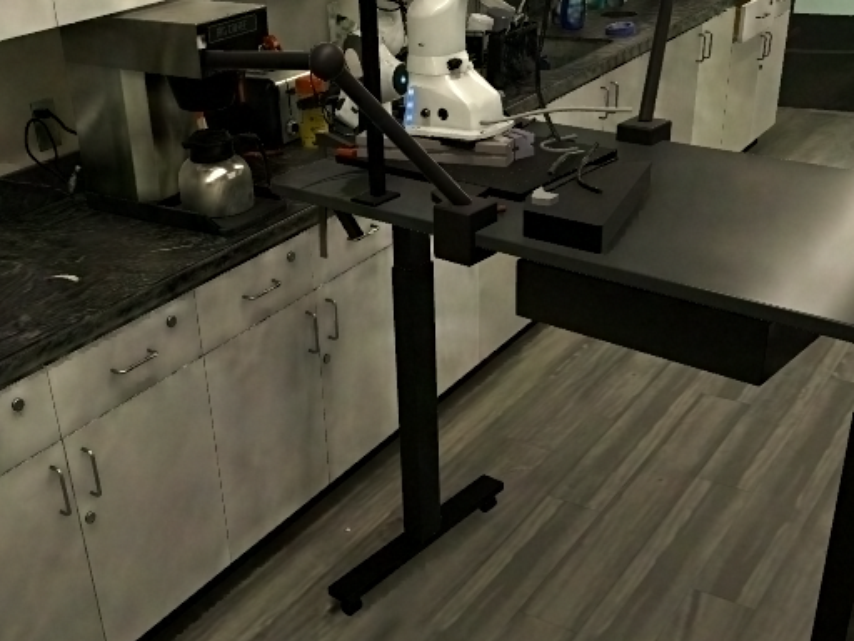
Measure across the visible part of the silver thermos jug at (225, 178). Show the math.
Real size ≈ 16.5 cm
Endpoints: (225, 140), (225, 216)
Size in the image = 216 - 140 = 76 px
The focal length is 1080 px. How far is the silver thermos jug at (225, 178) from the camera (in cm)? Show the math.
Distance = focal length × real size / size in the image = 1080 × 16.5 / 76 = 234.5 cm
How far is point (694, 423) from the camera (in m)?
3.202
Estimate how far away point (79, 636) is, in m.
2.210
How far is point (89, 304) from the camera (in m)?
2.062
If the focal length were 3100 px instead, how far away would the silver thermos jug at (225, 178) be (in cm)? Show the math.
Distance = focal length × real size / size in the image = 3100 × 16.5 / 76 = 673.0 cm
